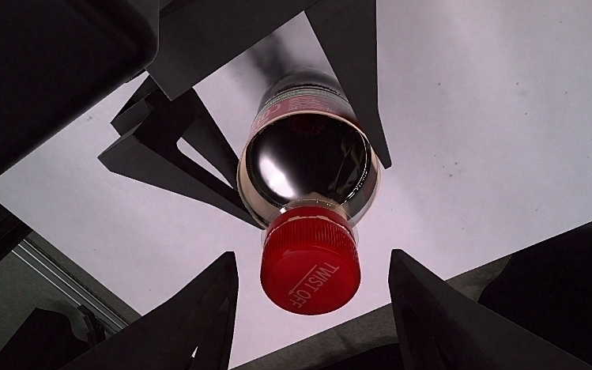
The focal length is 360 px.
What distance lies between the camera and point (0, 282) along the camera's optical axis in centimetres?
127.8

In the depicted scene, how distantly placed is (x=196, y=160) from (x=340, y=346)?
136.1cm

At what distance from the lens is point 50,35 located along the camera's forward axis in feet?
0.123

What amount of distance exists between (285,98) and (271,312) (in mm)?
246

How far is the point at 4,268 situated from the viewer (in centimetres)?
124.3

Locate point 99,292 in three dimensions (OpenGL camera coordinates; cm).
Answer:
(-71.3, -38.8, -129.4)

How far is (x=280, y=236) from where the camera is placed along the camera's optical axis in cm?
10.2

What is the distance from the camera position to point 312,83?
19.1 centimetres

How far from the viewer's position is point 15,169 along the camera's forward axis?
27.1cm

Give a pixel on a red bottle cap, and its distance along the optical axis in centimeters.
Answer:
(308, 258), 9.8 centimeters

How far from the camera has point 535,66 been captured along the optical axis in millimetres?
227

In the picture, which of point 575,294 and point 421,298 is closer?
point 421,298

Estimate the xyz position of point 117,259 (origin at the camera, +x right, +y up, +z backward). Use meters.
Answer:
(-0.158, -0.066, -0.315)

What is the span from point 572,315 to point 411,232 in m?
0.851

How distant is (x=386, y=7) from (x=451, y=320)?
19.5cm

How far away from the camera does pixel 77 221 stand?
29.4 cm

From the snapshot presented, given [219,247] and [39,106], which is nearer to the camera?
[39,106]

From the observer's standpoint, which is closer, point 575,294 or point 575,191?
point 575,191
